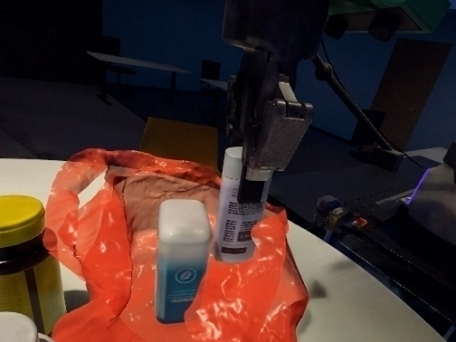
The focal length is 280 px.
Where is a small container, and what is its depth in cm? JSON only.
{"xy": [180, 233], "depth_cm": 20.2}
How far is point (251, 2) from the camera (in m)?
0.177
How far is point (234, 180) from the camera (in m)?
0.249
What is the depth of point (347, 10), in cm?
22.1
